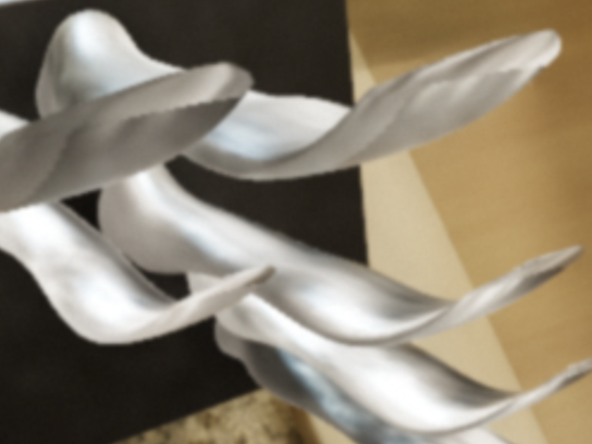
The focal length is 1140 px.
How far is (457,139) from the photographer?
0.50 m

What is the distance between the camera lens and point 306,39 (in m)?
0.28

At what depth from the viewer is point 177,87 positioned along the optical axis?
0.432 feet

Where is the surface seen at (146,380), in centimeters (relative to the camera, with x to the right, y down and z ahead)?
(-3.6, 3.8, 27.5)

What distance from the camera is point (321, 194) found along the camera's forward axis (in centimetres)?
28.9

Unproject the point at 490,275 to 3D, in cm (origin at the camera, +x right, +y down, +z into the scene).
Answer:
(8.1, 2.2, 48.4)

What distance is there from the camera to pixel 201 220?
218mm

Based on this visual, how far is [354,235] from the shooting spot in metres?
0.30

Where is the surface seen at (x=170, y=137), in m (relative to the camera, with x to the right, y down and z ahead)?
(-0.015, -0.010, 0.140)

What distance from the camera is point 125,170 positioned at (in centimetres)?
14.2

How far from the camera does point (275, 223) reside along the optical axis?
0.931 feet

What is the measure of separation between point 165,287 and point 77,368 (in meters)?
0.03

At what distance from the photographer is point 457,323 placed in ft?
0.56
